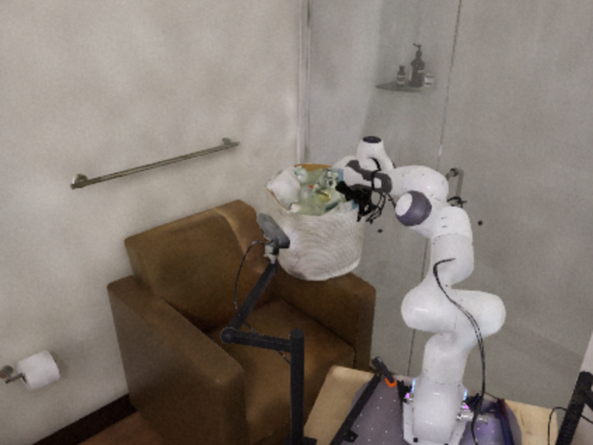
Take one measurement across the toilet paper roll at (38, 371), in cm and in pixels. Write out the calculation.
Actual size ≈ 11.1 cm
Edges: (31, 356), (44, 385)
Size in the image = √((44 − 31)² + (385 − 356)²) = 32 px
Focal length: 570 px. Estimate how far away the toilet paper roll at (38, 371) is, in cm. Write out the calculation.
Distance from the camera = focal length × actual size / size in the image = 570 × 11.1 / 32 = 197.7 cm
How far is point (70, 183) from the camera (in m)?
1.946
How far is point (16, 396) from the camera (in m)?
2.106
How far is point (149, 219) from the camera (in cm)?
223.6
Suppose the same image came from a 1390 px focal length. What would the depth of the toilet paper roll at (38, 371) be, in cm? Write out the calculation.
Distance from the camera = focal length × actual size / size in the image = 1390 × 11.1 / 32 = 482.2 cm
